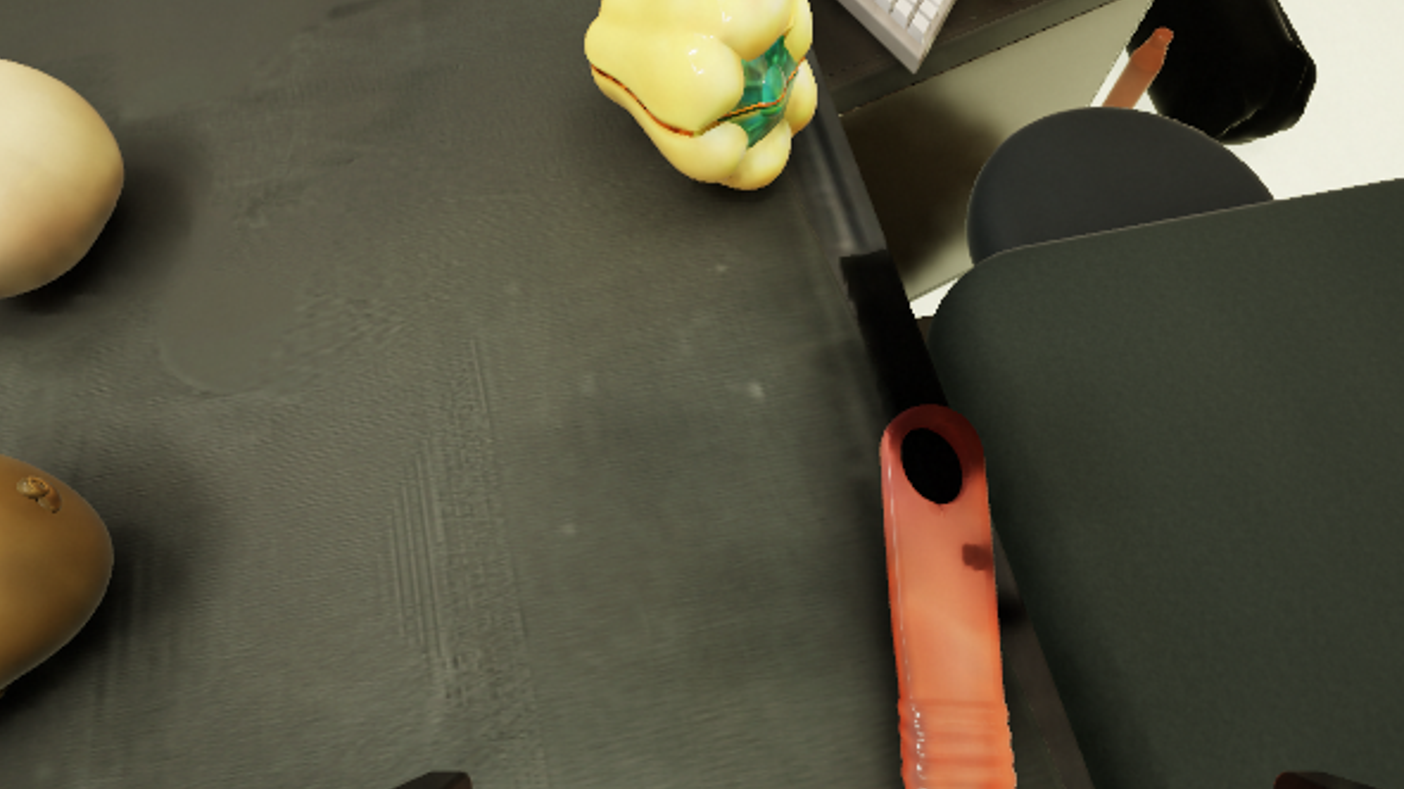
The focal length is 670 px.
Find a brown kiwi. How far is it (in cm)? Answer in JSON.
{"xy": [8, 554], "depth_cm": 11.3}
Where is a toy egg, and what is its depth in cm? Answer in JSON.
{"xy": [20, 181], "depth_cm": 14.8}
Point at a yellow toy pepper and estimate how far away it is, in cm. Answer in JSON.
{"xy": [716, 24], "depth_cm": 14.6}
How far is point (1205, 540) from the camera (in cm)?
39.7
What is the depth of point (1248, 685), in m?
0.365
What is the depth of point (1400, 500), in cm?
40.9
